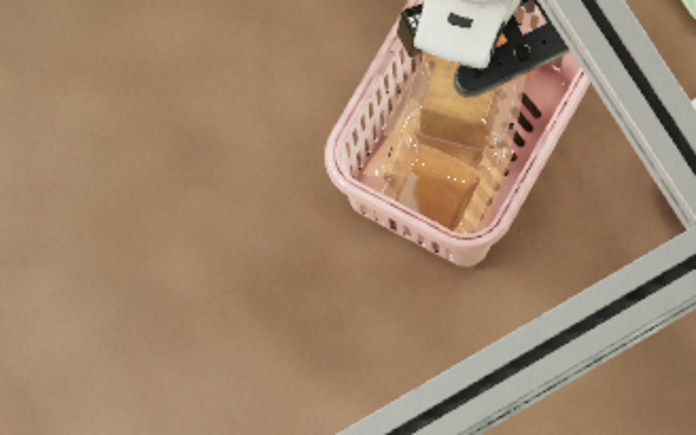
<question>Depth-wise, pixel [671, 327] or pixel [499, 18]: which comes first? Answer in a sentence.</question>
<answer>In the depth comparison of pixel [671, 327] and pixel [499, 18], the closer one is pixel [499, 18].</answer>
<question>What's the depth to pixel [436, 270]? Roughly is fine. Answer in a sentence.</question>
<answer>The camera sees pixel [436, 270] at a depth of 3.2 metres.</answer>
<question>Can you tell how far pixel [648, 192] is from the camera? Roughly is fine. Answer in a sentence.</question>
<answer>Along the camera's viewing axis, pixel [648, 192] is 3.2 metres out.</answer>
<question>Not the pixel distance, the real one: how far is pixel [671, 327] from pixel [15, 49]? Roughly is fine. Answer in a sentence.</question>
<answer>The straight-line distance between pixel [671, 327] and pixel [15, 49] is 0.8 metres.</answer>
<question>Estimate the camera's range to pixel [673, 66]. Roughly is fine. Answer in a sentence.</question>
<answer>From the look of it, pixel [673, 66] is 3.3 metres from the camera.</answer>
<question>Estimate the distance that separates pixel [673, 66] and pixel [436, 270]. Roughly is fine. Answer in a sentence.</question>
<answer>The real-world distance between pixel [673, 66] and pixel [436, 270] is approximately 0.3 metres.</answer>
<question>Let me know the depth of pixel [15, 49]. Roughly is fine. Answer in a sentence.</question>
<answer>The camera depth at pixel [15, 49] is 3.3 metres.</answer>
